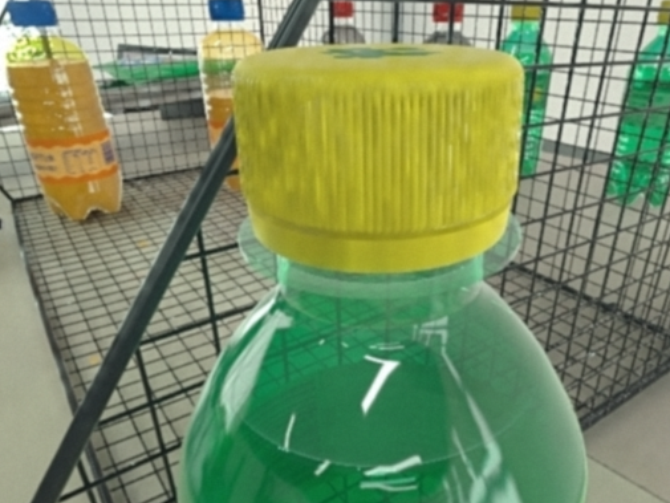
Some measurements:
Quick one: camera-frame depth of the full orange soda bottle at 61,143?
0.437 m
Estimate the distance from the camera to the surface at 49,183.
0.451 m
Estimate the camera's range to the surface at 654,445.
0.204 m
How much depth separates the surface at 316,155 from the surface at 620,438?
0.164 m
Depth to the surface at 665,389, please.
0.234 m
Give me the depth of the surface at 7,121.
0.580 m
